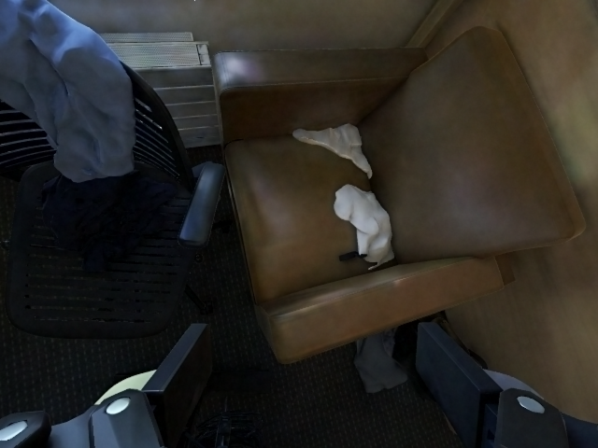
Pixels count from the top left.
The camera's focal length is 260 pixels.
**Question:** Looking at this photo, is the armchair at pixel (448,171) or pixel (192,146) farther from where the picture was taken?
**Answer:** pixel (192,146)

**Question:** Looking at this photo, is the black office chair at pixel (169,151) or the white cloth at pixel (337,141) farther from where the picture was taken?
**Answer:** the white cloth

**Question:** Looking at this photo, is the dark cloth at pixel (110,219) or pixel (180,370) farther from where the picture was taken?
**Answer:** the dark cloth at pixel (110,219)

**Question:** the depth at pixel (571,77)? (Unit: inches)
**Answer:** 24.0 inches

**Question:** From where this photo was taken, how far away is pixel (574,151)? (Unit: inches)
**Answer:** 24.9 inches

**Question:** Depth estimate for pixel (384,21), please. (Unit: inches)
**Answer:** 35.6 inches

